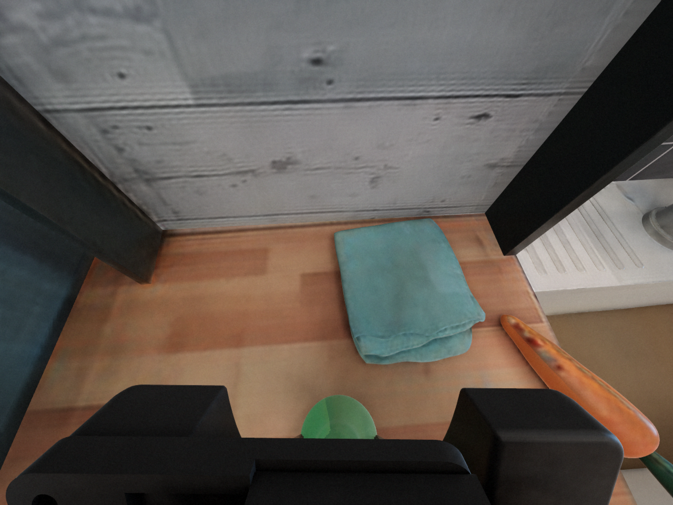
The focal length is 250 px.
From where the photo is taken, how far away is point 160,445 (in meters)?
0.035

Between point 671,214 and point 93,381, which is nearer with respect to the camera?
point 93,381

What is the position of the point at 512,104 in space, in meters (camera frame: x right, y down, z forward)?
(0.111, -0.093, 0.157)

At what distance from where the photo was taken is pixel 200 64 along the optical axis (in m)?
0.128

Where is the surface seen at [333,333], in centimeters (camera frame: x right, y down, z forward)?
(-0.3, 6.4, 19.9)

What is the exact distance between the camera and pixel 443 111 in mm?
158

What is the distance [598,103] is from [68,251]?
408 millimetres

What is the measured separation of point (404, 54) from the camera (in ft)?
0.425

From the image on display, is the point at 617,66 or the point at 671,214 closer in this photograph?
the point at 617,66

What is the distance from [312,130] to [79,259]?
24.8 centimetres

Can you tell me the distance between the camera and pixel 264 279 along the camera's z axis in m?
0.222

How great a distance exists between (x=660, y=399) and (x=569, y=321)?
0.099 m

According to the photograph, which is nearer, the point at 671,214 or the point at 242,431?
the point at 242,431

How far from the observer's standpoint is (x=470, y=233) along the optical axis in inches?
9.62

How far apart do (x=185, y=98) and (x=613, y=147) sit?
0.242 metres

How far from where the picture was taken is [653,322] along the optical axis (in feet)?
0.971

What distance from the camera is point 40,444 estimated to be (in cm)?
16.5
